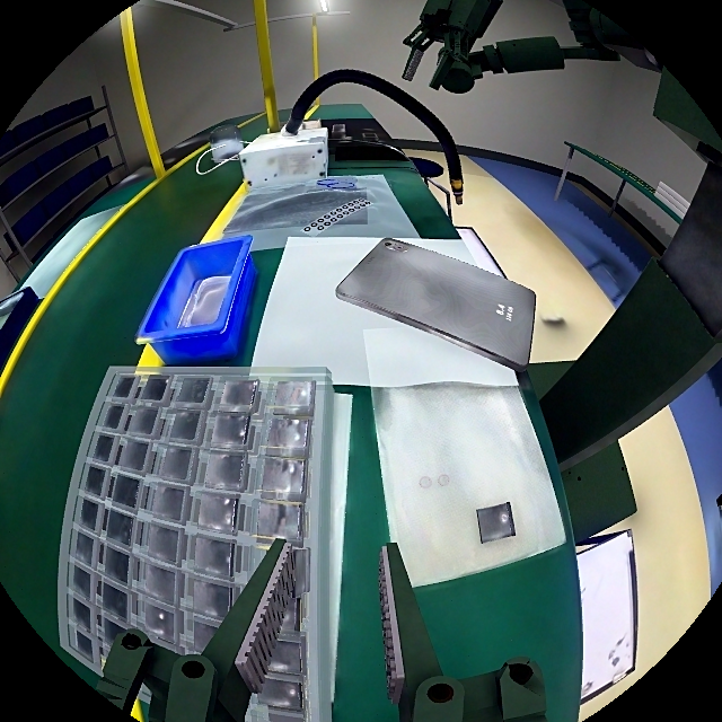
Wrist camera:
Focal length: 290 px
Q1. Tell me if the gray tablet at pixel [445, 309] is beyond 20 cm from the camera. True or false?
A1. true

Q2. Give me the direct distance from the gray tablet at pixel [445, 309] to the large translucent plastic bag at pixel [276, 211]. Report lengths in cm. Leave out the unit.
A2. 32.4

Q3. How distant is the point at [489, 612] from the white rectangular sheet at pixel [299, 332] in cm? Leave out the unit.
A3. 28.3

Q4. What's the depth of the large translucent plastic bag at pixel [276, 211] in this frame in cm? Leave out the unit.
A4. 41.7

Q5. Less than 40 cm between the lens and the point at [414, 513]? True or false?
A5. true

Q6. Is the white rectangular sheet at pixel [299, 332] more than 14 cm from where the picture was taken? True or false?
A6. true

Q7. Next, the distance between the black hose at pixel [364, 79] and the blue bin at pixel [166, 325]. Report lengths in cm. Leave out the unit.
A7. 54.5

